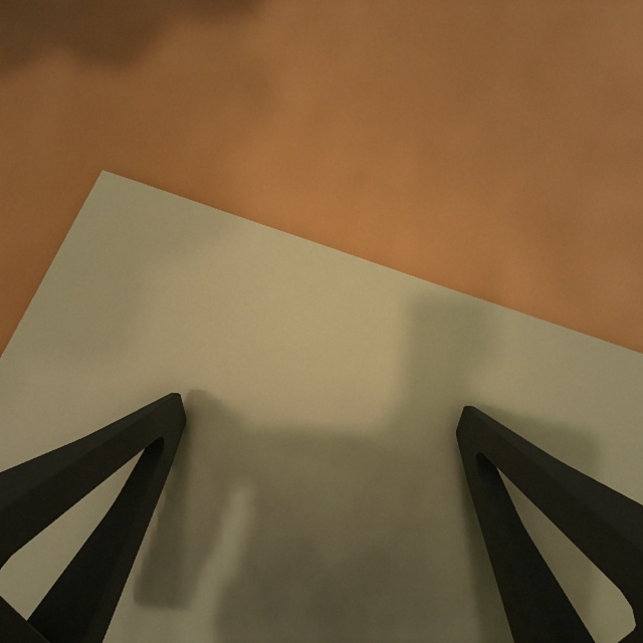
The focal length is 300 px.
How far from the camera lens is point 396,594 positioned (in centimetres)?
10.3

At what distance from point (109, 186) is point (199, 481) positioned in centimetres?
12.6

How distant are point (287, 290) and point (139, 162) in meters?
0.09

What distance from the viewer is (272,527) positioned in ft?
0.35

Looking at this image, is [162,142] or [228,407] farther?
[162,142]

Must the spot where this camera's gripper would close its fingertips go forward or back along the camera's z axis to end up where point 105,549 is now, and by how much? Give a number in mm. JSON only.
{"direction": "back", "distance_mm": 29}

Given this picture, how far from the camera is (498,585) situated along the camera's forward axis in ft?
0.27

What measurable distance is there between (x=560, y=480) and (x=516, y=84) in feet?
0.56

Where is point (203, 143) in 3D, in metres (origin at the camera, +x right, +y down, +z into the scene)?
(-0.053, -0.080, 0.137)

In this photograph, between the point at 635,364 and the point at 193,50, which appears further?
the point at 193,50

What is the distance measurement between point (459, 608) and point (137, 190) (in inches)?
7.83

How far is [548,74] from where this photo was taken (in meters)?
0.14

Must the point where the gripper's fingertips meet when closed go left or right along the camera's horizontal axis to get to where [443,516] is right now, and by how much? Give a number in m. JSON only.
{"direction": "right", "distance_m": 0.044}

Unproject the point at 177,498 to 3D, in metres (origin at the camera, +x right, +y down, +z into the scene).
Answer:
(-0.052, 0.064, 0.109)

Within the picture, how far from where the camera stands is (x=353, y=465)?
0.363 ft

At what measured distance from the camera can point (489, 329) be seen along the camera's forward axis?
12.0 cm

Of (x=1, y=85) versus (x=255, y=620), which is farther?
(x=1, y=85)

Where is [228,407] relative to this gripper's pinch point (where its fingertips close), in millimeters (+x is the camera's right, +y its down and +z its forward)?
(-35, 0, 5)

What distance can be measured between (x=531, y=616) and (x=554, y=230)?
133mm

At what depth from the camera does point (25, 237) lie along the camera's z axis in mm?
129

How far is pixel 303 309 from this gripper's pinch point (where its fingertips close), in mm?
40

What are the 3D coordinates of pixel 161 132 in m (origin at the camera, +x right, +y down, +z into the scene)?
(-0.073, -0.086, 0.138)

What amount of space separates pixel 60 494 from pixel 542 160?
200 mm

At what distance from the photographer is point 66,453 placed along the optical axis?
68 mm

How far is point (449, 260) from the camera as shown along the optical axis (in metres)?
0.13
